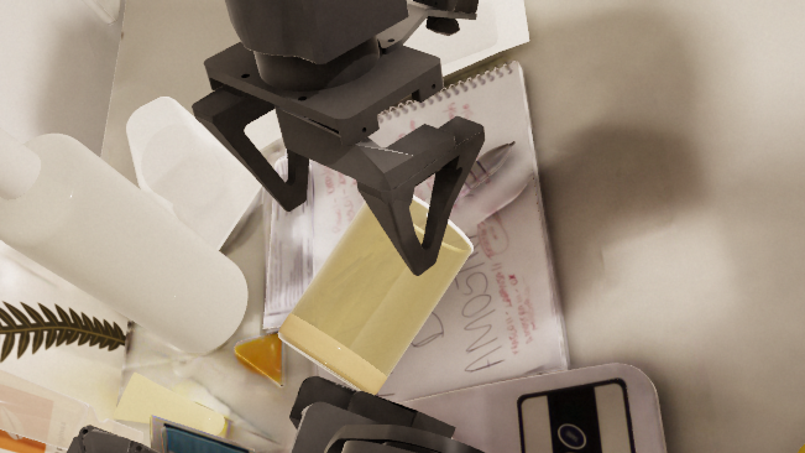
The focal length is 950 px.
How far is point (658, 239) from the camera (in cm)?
52.9
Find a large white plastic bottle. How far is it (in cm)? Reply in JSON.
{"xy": [125, 266], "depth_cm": 53.5}
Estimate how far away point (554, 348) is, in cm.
51.6
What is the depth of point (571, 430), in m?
0.481
